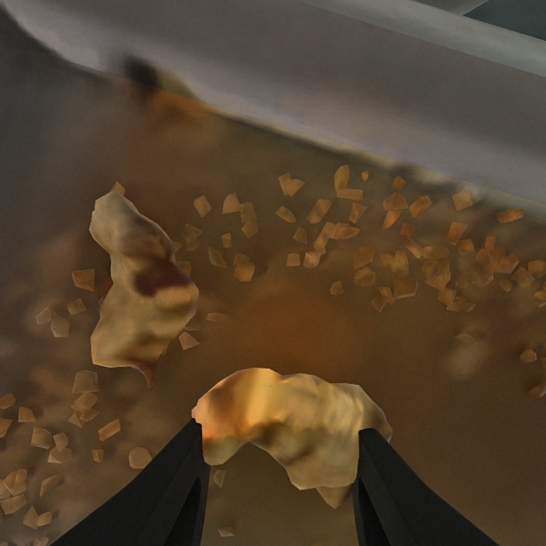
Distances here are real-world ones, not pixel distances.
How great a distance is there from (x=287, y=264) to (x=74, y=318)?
7.6 cm

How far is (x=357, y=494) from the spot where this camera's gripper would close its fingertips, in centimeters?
2.4

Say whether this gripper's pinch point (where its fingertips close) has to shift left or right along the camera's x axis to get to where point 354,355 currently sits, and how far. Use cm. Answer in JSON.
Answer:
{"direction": "right", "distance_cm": 2.7}

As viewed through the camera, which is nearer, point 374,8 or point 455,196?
point 374,8

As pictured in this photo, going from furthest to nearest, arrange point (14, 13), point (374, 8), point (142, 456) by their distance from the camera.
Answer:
point (142, 456), point (14, 13), point (374, 8)

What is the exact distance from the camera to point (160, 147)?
5.25 inches

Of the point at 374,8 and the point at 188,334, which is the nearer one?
the point at 374,8

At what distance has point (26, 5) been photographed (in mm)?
113

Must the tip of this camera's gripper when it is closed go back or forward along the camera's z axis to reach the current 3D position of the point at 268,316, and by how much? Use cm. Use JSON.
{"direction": "forward", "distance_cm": 3.1}

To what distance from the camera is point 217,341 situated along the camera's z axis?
138 mm

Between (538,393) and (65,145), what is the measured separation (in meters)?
0.180

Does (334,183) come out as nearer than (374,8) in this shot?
No

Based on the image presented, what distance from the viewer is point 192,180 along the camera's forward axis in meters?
0.134

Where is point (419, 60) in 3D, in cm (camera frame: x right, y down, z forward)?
(3.7, -5.3, 10.0)

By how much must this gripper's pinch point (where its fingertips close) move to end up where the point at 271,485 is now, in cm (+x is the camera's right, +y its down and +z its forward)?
(-0.2, 3.4, 3.5)

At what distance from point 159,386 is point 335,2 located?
0.125 m

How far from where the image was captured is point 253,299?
5.39 inches

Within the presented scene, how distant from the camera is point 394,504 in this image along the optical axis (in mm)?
66

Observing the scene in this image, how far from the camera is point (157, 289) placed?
0.123 m

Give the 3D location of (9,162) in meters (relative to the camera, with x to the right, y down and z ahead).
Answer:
(-0.088, -0.037, 0.134)

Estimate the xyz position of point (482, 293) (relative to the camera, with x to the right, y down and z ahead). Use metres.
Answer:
(0.072, 0.007, 0.137)

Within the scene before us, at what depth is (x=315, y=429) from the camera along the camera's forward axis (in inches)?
3.56

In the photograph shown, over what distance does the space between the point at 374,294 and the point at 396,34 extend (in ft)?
0.252

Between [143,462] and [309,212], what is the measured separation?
10.4cm

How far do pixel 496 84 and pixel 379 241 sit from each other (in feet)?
0.179

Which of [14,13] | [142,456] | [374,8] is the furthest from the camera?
[142,456]

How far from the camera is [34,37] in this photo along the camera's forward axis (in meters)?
0.122
